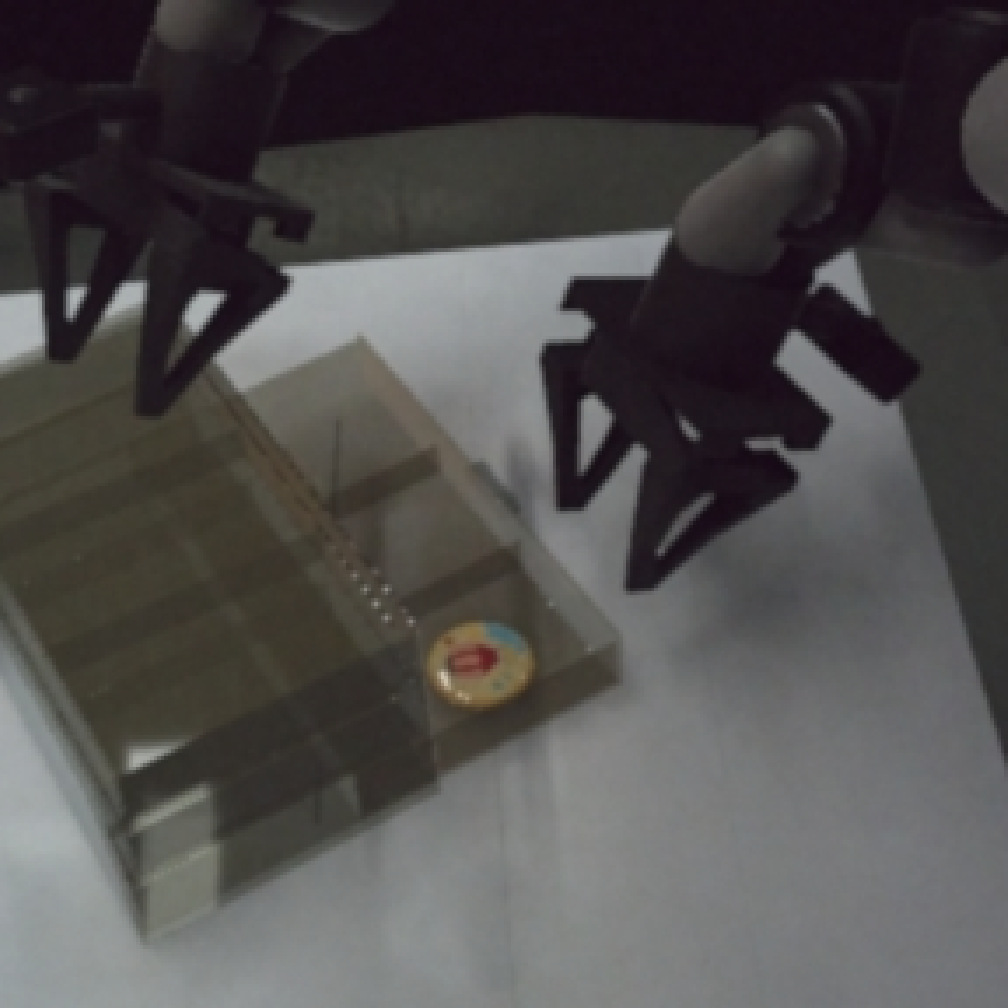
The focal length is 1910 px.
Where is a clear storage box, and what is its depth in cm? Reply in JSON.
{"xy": [236, 743], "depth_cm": 68.2}
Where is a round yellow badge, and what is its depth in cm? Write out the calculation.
Position in the image: (474, 659)
Opposite edges: (434, 685), (524, 640)
Span in pixels = sqrt((524 - 434)^2 + (685 - 640)^2) = 101 px
Real span: about 4.3 cm
Depth = focal length * real span / span in pixels = 1910 * 4.3 / 101 = 81.3 cm
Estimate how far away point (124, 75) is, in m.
1.972
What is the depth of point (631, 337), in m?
0.731
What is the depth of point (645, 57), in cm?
194.5
